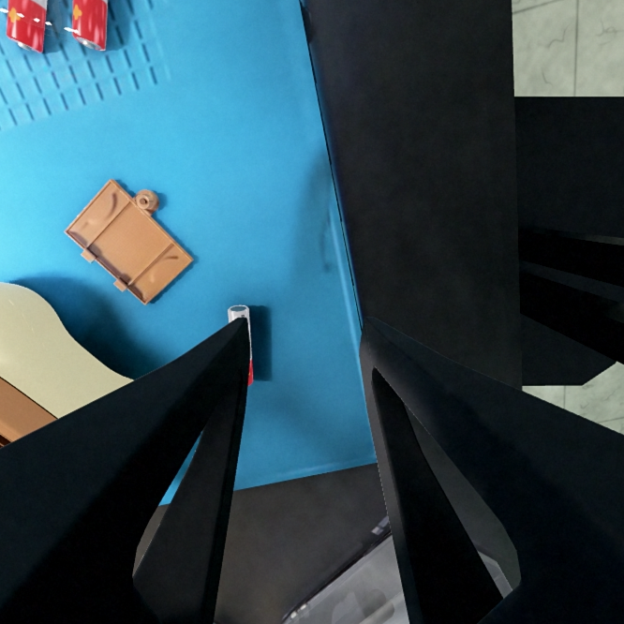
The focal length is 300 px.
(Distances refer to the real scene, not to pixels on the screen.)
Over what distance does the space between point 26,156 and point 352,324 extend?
170 millimetres

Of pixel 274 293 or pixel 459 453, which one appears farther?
pixel 274 293

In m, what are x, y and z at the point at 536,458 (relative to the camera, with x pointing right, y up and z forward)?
(0.021, -0.014, 0.030)

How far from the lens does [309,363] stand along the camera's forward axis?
6.60 inches

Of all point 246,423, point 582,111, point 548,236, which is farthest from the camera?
point 582,111

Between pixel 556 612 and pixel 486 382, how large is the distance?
2.4 centimetres

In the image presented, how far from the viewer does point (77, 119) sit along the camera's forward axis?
0.385ft

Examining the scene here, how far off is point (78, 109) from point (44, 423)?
0.135 m

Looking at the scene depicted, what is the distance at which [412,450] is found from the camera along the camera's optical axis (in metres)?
0.070

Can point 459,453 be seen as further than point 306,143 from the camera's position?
No

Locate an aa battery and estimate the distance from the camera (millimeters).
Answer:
(29, 32), 99 millimeters

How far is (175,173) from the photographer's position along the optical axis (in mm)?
128

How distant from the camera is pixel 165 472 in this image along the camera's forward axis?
1.40 inches

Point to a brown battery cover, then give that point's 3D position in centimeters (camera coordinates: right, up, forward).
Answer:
[137,264], at (-8.6, 2.3, 14.0)

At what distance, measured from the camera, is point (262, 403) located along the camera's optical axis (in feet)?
0.575

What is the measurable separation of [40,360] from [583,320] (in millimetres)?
611

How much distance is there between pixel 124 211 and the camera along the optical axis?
0.130 meters

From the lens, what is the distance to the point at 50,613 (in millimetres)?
20

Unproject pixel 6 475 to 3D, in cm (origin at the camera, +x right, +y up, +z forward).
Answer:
(-2.7, -1.4, 2.5)
